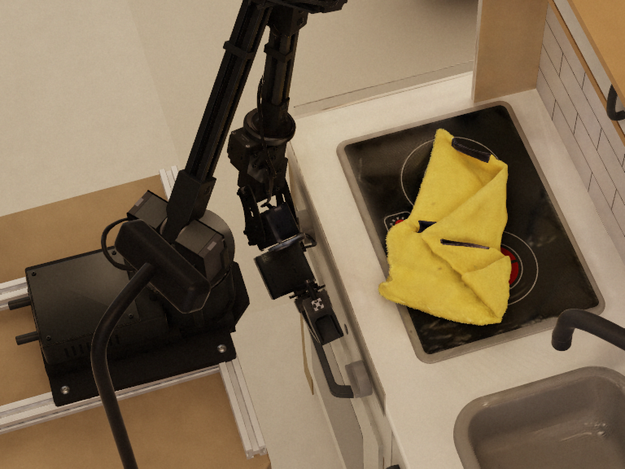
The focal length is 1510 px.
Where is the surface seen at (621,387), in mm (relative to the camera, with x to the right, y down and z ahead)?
(294, 145, 1436)

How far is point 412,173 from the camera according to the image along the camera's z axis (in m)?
1.581

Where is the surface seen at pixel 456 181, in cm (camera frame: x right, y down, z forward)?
(14.9, -5.5, 155.6)

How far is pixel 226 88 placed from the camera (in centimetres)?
132.4

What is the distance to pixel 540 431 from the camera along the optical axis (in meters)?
1.480

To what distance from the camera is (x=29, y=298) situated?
57.01 inches

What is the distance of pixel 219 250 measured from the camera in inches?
54.29

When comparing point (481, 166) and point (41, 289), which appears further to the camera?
point (481, 166)

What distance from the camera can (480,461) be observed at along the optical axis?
1.466 m

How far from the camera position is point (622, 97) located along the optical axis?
42.97 inches

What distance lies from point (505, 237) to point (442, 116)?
6.52 inches

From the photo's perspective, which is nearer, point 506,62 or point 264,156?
point 264,156

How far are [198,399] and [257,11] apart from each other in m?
0.396

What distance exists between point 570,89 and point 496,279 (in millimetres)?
219

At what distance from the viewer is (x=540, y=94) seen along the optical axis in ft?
5.355

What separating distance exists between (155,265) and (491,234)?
468 millimetres
